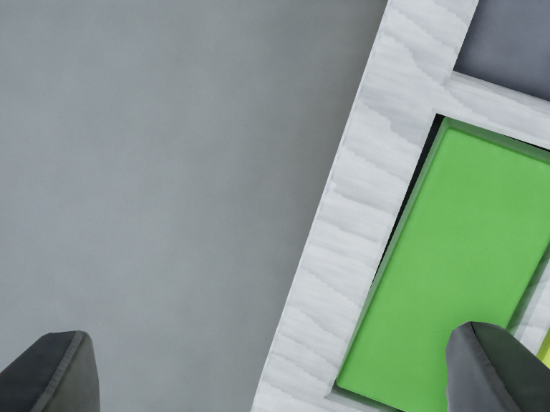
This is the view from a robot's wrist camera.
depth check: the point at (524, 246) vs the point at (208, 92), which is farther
point at (208, 92)
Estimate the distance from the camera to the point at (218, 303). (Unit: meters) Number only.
0.225
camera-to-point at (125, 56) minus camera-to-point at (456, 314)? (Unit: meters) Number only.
0.081
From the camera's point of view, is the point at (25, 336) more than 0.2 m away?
Yep
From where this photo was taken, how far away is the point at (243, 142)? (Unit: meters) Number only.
0.209
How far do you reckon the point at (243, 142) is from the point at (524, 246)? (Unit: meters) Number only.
0.101
